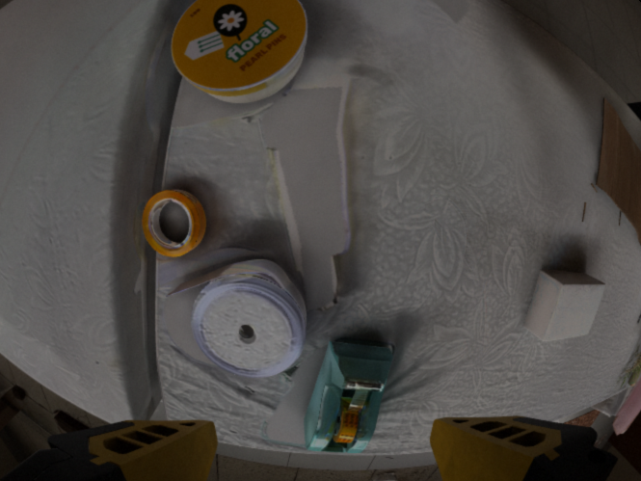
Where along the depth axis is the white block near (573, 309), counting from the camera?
19.0cm
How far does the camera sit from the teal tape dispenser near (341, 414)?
19.0cm
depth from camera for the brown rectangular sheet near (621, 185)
19.5cm
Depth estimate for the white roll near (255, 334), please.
18.0cm
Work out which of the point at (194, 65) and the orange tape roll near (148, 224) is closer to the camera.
the point at (194, 65)
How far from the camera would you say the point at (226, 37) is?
13.3cm
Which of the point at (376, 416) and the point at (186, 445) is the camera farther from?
the point at (376, 416)
